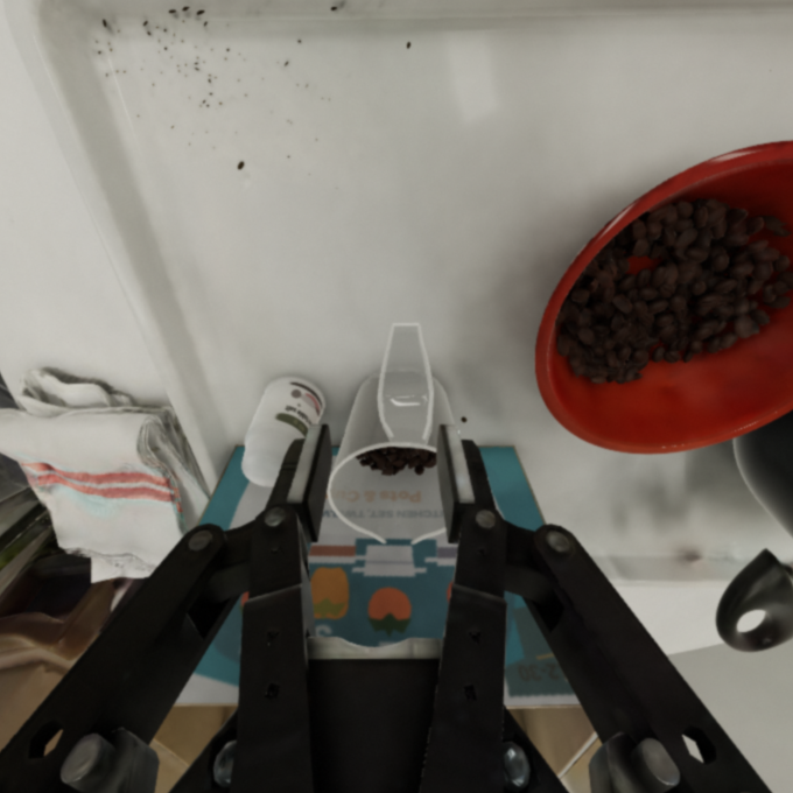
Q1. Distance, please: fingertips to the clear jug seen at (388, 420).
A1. 0.023 m.

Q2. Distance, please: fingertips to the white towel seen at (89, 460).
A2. 0.247 m.

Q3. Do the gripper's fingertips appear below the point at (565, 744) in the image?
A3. No.

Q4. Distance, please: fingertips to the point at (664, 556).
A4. 0.396 m.

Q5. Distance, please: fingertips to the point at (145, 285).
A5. 0.168 m.

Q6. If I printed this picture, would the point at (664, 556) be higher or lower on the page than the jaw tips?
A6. Lower.

